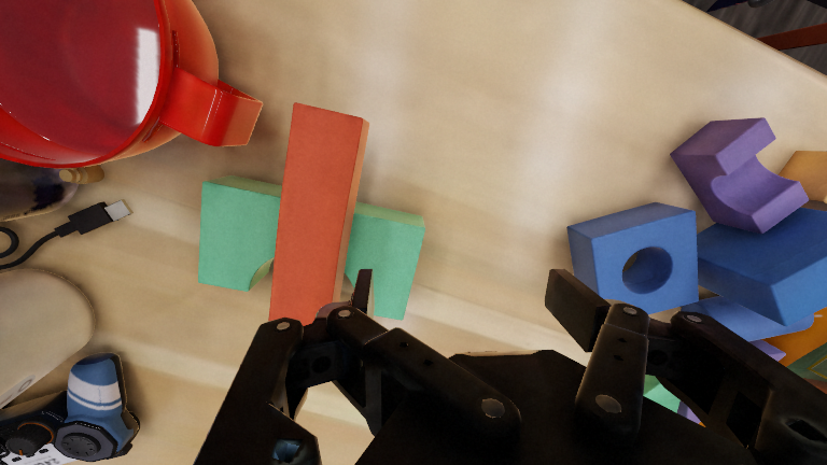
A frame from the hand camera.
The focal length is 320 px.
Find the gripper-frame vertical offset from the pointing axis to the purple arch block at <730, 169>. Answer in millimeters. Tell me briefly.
The gripper should go 47 mm up.
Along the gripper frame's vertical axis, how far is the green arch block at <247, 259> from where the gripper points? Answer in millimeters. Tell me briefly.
You'd move 15 mm down.
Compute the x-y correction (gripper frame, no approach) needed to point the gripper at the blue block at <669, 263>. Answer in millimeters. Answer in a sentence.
It's 173 mm right and 23 mm down in the gripper's frame.
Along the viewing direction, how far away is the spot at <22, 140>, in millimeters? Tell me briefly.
176 mm from the camera.
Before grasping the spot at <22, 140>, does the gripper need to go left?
yes
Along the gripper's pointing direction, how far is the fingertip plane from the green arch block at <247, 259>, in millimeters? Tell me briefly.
The green arch block at <247, 259> is 62 mm ahead.
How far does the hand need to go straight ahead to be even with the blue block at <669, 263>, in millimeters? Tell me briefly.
It's 57 mm.
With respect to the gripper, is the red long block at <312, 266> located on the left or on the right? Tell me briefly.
Pretty sure it's left.
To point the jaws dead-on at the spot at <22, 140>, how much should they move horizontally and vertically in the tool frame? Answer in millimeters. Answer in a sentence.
It's 237 mm left and 67 mm up in the gripper's frame.
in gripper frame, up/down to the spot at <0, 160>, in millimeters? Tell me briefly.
That's 55 mm up, gripper frame.
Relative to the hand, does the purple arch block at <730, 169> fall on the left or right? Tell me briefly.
Should be right.
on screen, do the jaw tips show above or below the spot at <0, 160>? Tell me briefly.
The jaw tips appear below the spot at <0, 160> in the 2D image.
